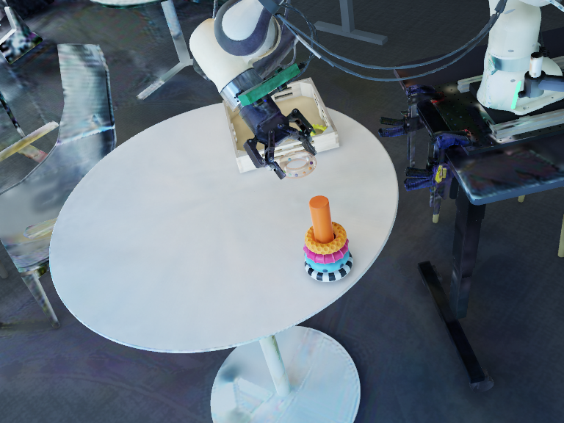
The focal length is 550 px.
1. Please report the distance between the lens and the spot at pixel (191, 167).
[1] 71 cm
[2] 156 cm
2
2. Less than 76 cm between the lens and the orange ring at (316, 247)?
[1] Yes
[2] No
2
3. Identify the one closer to the camera: the orange stand at (320, 217) or the spot at pixel (177, 201).
[1] the spot at pixel (177, 201)
[2] the orange stand at (320, 217)
2
4. Work out how far the clear ring at (281, 161) is from the camera's viewpoint.
[1] 58 cm
[2] 30 cm
[3] 114 cm
[4] 225 cm
3
